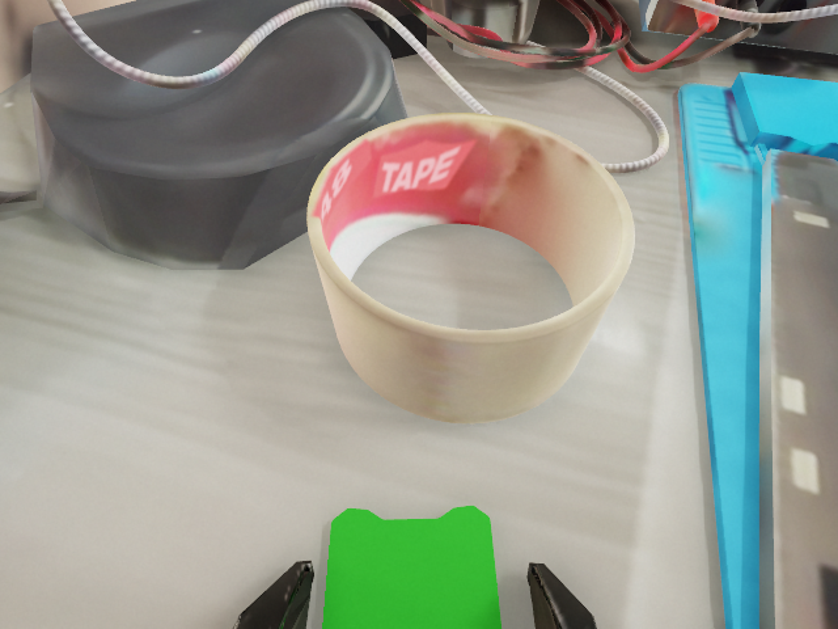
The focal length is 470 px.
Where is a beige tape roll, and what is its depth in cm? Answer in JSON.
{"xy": [525, 172], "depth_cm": 15.4}
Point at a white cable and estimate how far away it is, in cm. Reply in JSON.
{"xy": [758, 19], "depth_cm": 20.9}
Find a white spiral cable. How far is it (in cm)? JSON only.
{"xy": [227, 64], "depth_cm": 17.5}
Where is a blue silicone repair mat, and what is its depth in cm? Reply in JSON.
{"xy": [732, 239], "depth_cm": 17.3}
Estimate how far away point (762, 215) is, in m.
0.179
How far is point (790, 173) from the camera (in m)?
0.185
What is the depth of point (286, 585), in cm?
10.0
